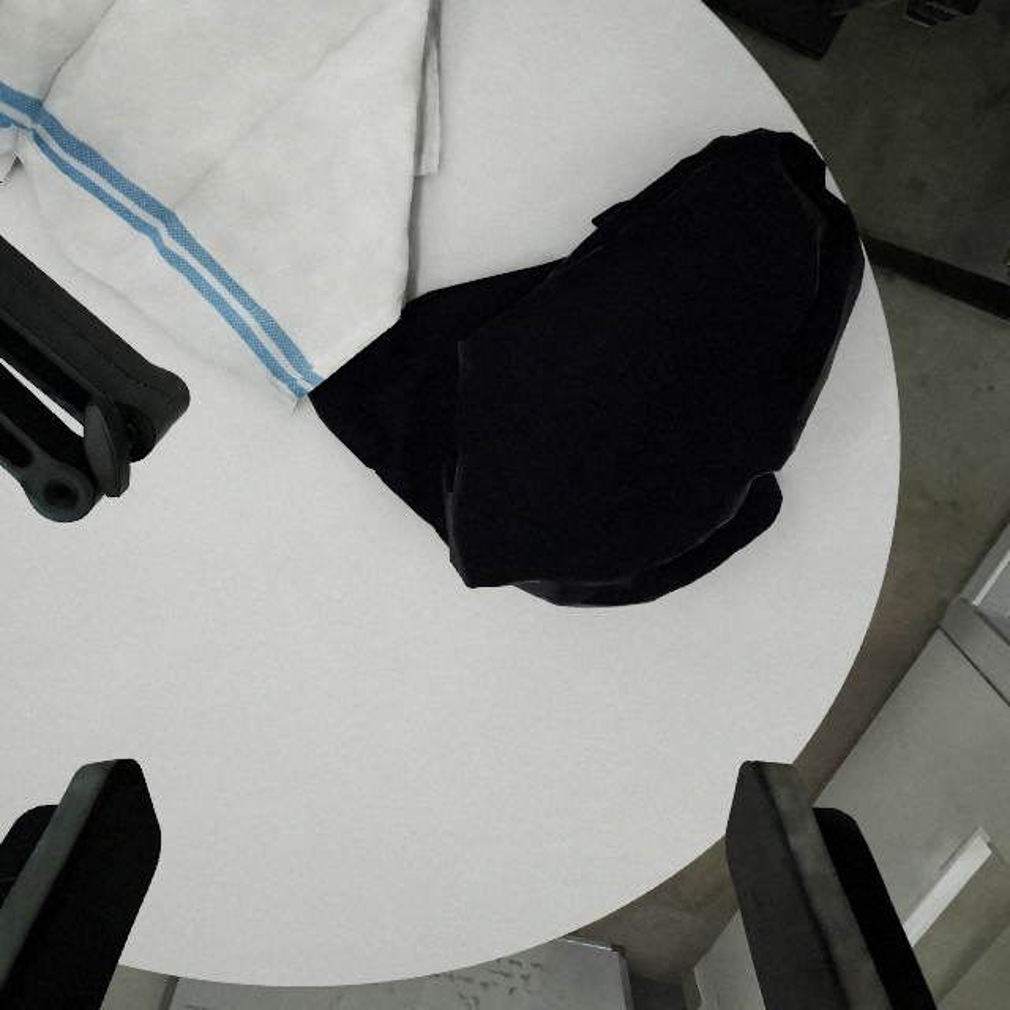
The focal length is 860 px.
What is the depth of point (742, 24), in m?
1.107
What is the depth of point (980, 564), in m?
1.473
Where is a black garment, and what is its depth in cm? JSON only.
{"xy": [718, 324], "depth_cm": 47.7}
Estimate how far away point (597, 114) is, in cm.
50.2
